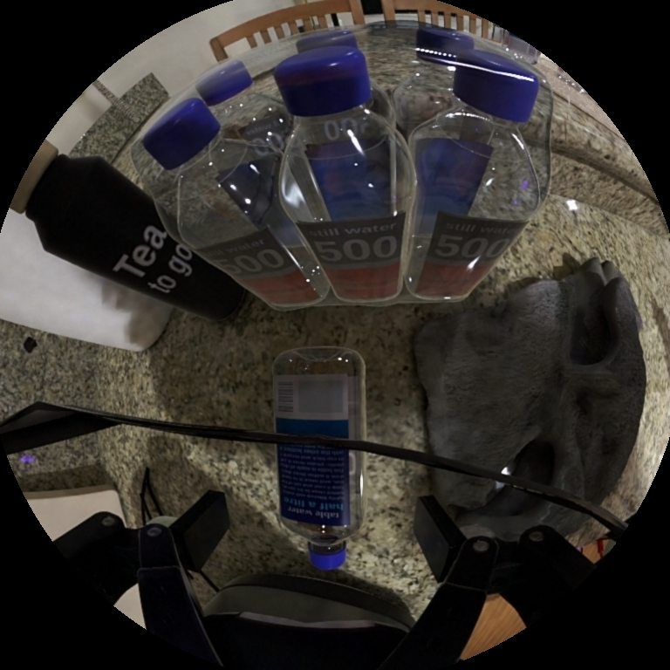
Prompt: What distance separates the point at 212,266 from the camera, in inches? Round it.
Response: Looks like 7 inches.

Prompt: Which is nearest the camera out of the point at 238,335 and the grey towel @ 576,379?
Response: Looks like the grey towel @ 576,379.

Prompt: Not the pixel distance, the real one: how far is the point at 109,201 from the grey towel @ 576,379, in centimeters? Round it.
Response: About 34 centimeters.

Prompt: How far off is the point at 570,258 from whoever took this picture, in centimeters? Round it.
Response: About 17 centimeters.

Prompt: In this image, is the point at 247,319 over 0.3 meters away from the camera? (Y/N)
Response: N.

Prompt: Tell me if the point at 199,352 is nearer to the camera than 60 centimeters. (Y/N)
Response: Y.

